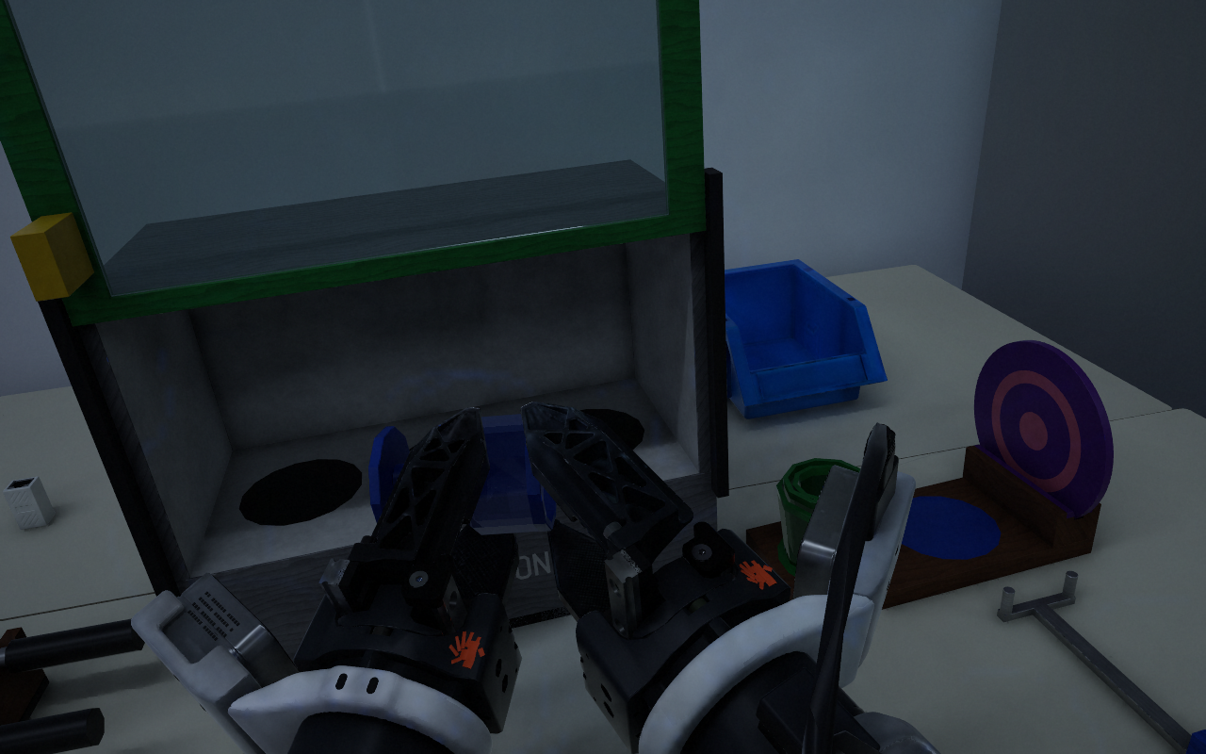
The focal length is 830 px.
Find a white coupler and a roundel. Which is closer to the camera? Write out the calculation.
White coupler: at (21, 502), depth ≈ 62.0 cm
Roundel: at (1064, 432), depth ≈ 48.5 cm
Comparison: 48.5 < 62.0
Closer to the camera: roundel
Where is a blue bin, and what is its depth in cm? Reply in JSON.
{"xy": [770, 306], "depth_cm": 80.7}
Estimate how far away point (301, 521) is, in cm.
46.5
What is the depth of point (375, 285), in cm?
52.4
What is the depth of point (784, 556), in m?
0.509
